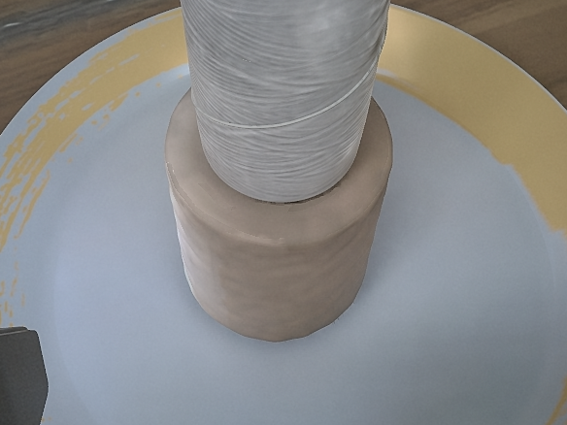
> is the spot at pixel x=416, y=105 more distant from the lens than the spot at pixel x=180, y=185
Yes.
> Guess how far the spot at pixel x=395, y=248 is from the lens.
35.8cm.
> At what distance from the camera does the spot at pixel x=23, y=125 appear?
36.6cm.
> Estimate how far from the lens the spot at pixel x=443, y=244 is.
35.9cm.
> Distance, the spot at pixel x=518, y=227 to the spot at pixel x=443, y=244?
3.2cm.
